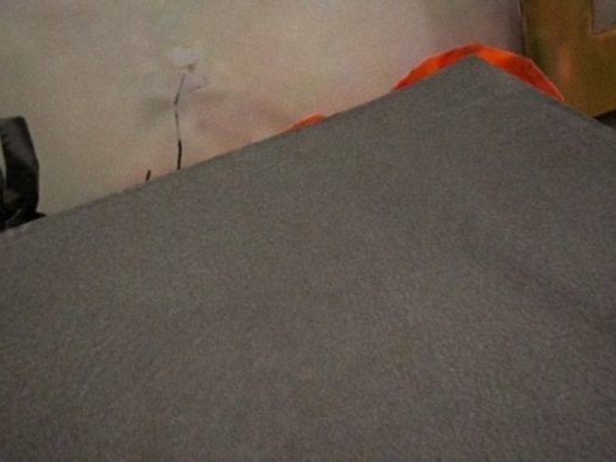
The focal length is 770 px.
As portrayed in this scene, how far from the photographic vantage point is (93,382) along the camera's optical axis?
18.75 inches

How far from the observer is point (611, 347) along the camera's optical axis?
1.315 feet

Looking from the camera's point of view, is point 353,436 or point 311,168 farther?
point 311,168

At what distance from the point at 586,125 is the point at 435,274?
0.216m

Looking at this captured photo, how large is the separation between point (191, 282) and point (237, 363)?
0.108 metres

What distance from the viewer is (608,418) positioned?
14.26 inches

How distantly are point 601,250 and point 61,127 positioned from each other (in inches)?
63.82

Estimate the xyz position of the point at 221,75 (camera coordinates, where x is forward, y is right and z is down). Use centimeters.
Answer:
(192.8, -21.8, -39.2)

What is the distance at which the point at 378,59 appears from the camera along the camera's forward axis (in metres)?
2.035

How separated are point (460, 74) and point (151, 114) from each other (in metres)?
1.284

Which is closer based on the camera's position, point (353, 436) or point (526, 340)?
point (353, 436)

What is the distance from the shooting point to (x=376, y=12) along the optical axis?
1.977m

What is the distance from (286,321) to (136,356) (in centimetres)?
9.9

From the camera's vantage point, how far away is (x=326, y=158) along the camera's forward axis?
0.671m

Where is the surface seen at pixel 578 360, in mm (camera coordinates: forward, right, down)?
(398, 139, 67)

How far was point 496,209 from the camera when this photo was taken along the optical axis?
53.7 cm

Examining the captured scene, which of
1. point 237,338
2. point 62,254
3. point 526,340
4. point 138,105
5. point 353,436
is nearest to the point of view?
point 353,436

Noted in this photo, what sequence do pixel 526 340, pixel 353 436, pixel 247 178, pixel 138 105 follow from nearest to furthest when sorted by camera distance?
pixel 353 436
pixel 526 340
pixel 247 178
pixel 138 105

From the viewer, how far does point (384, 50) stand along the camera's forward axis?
2.029 metres

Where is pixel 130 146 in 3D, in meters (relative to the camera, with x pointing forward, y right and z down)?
(1.937, -0.452, -0.216)

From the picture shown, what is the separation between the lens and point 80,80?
183.1cm

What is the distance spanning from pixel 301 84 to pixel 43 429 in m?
1.636

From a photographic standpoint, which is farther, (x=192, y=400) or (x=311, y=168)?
(x=311, y=168)
